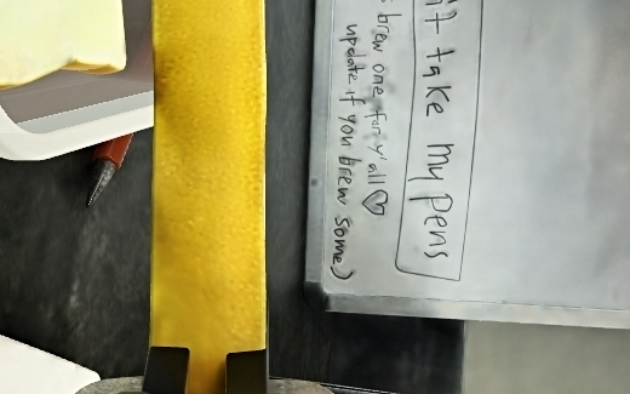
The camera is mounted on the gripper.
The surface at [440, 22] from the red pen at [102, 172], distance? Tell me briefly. The distance is about 33.7 centimetres.
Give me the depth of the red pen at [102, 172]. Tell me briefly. Depth: 39.2 centimetres.
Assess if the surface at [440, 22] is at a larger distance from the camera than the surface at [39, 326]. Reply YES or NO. YES
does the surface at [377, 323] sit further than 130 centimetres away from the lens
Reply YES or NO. NO
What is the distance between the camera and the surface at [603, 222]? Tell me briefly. Roughly 66.7 centimetres.
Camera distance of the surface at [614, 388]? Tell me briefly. Around 71.8 centimetres.
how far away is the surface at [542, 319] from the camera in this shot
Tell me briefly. 67.2 centimetres.
